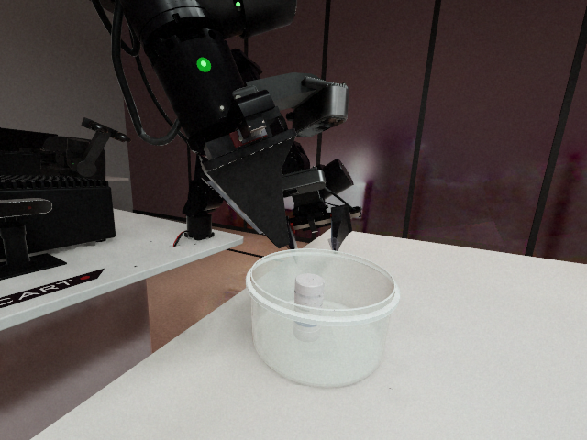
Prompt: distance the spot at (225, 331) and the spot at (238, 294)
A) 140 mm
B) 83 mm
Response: B)

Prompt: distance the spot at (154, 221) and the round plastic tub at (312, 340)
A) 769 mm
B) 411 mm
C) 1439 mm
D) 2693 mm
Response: A)

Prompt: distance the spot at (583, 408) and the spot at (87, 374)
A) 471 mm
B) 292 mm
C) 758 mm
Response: C)

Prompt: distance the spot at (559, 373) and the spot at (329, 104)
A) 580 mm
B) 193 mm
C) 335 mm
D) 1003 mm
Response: C)

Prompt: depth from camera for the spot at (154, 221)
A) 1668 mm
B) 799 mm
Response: B)

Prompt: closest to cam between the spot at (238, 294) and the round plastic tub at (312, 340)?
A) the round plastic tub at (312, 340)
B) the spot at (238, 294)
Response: A)

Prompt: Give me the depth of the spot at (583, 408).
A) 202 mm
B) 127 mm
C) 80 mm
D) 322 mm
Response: A)

